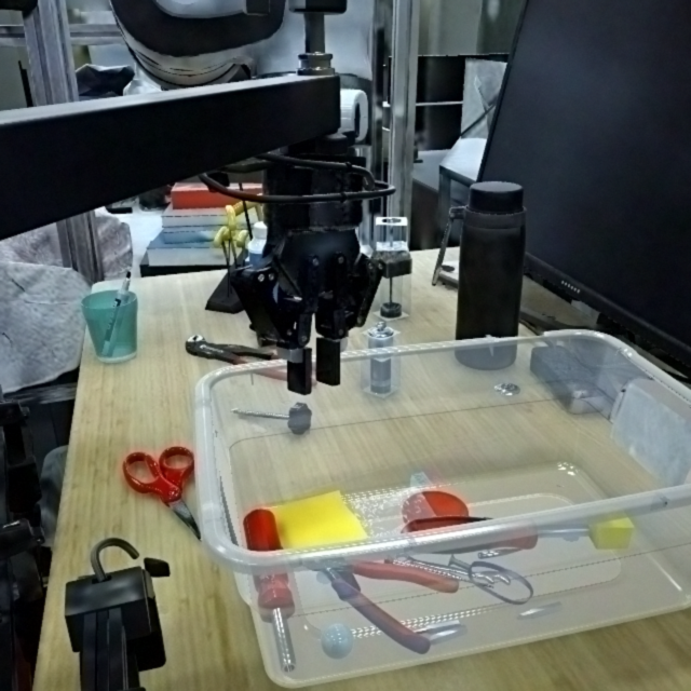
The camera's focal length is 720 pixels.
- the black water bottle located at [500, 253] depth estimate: 869 mm
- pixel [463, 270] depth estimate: 904 mm
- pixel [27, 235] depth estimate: 1527 mm
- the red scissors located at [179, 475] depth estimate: 710 mm
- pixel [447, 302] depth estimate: 1170 mm
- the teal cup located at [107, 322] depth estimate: 944 mm
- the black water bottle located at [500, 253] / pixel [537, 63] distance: 437 mm
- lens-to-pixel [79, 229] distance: 1323 mm
